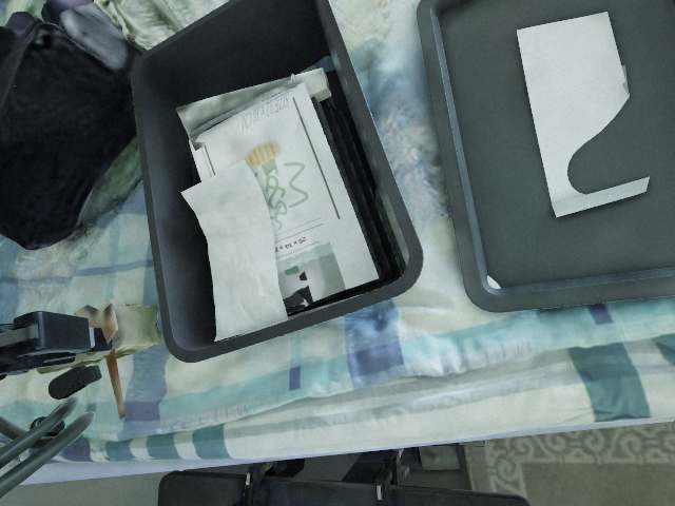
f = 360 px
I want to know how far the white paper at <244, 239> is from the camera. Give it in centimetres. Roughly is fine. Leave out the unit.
36
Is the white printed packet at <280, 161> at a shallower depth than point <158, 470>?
yep
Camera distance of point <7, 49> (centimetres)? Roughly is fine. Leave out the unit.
54
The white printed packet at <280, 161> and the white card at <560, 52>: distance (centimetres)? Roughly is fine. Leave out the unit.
30
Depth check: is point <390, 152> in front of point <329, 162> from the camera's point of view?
nope
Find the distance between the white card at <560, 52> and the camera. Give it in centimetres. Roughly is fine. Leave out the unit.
35
